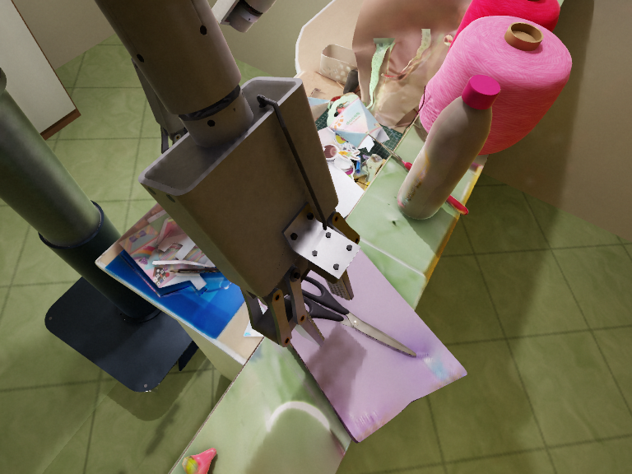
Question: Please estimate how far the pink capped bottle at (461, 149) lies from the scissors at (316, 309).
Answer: 0.7 feet

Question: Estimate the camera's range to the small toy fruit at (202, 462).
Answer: 1.0 feet

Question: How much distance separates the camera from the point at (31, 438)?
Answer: 4.5 feet

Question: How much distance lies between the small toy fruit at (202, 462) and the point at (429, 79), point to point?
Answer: 2.6 feet

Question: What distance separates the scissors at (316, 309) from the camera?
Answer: 1.3 feet

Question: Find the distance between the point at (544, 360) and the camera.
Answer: 5.5 feet

